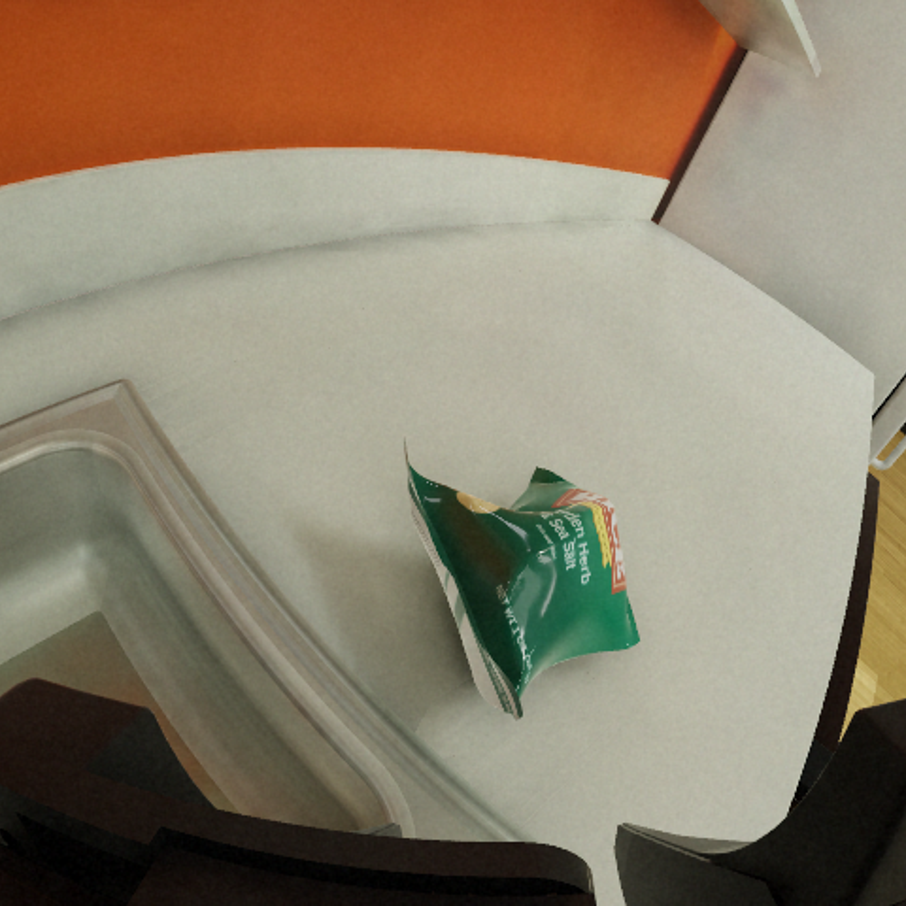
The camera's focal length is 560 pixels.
The green chip bag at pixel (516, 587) is located 10.5 cm from the end effector's fingertips.
Point (104, 550) lies to the gripper's left.
The planar move that aligns the end effector with point (540, 506) is 1.5 cm right and 4.5 cm up.
Measured from the fingertips in the gripper frame, point (138, 470) lies 20.8 cm left, 6.6 cm up and 15.5 cm forward.
The axial distance from the jaws to point (104, 550) is 18.9 cm.
In the pointing direction, the distance still to close between the jaws and point (540, 506) is 17.4 cm.
